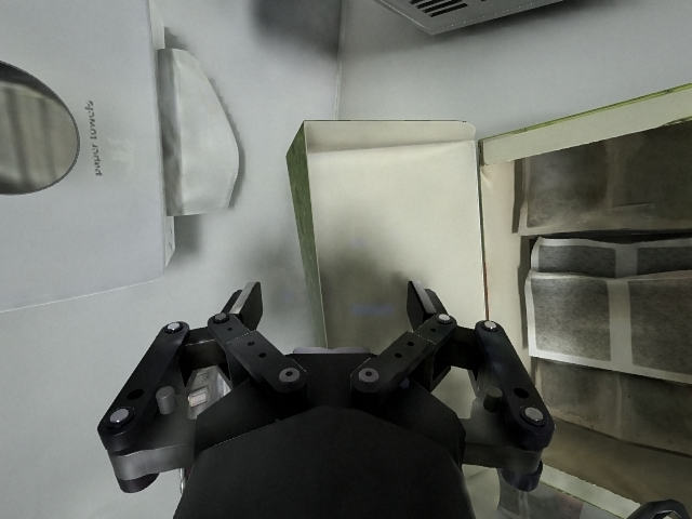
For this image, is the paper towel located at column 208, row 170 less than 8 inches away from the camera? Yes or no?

no

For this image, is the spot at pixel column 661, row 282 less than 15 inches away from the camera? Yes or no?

yes

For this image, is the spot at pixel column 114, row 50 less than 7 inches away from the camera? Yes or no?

no

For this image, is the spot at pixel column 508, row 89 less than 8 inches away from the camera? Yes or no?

no

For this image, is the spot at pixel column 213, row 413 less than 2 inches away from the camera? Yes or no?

no

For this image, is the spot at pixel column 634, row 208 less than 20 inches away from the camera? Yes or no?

yes

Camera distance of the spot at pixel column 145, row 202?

10.1 inches

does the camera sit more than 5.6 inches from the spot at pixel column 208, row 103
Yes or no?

yes

